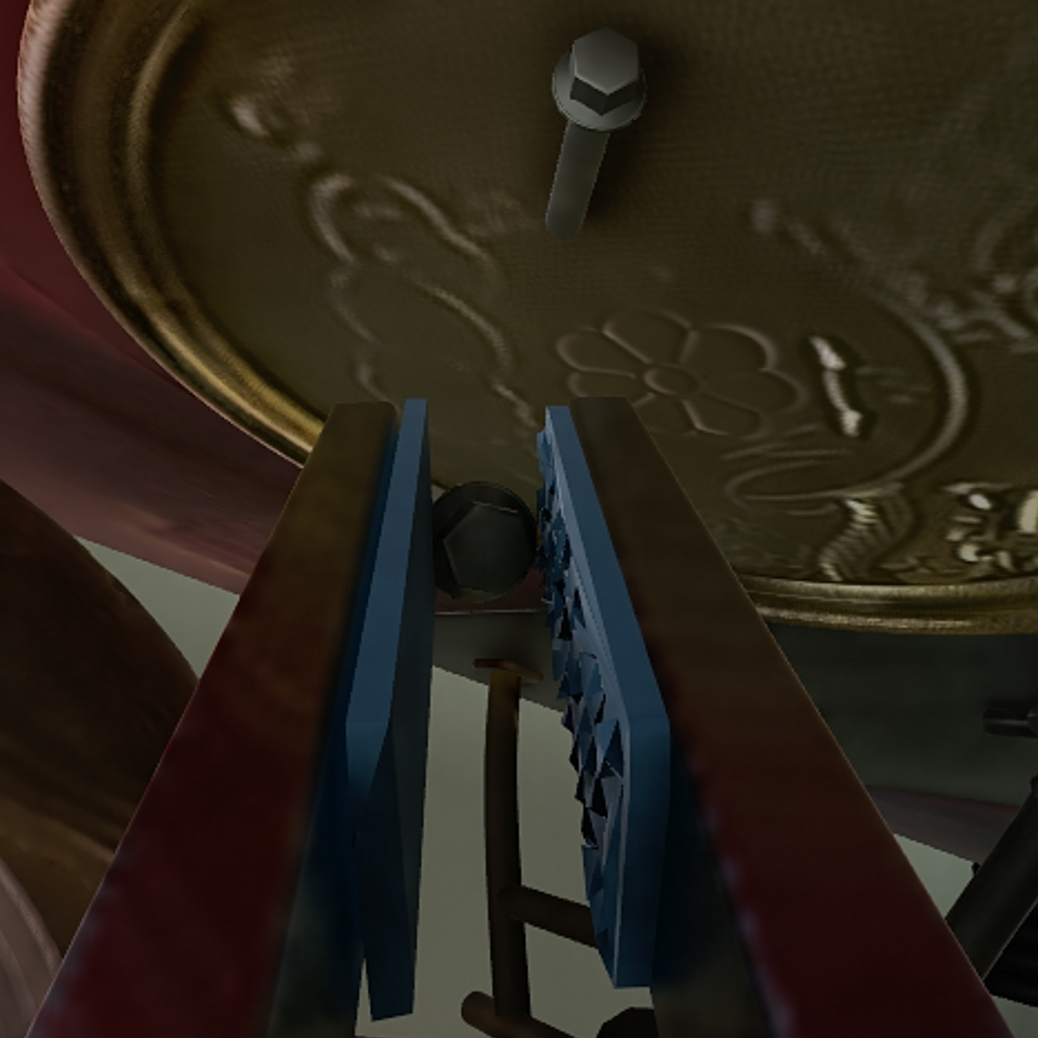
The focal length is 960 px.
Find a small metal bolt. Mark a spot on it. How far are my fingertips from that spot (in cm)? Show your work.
Where the fingertips would meet: pixel (483, 494), depth ≈ 9.6 cm
Small metal bolt: pixel (484, 555), depth ≈ 9.0 cm
Ahead = object depth - fingertip depth = 9.0 - 9.6 = -0.6 cm
Right of the fingertips ≈ 0.0 cm
Down from the fingertips ≈ 0.6 cm
Total distance = √(ahead² + right² + down²) = √((-0.6)² + 0.0² + 0.6²) = 0.8 cm
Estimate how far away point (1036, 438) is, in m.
0.189
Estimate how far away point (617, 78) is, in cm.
11.6
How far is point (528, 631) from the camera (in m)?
0.493
